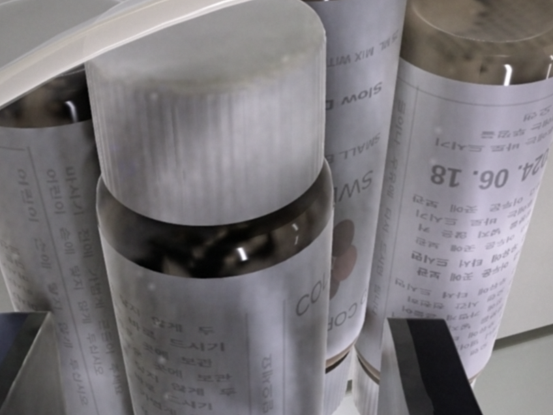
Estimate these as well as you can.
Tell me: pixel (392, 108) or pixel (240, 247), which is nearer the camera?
Pixel (240, 247).

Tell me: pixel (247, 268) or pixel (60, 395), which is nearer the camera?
Pixel (247, 268).

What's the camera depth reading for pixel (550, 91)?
93 millimetres.

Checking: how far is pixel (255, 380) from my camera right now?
81 millimetres.

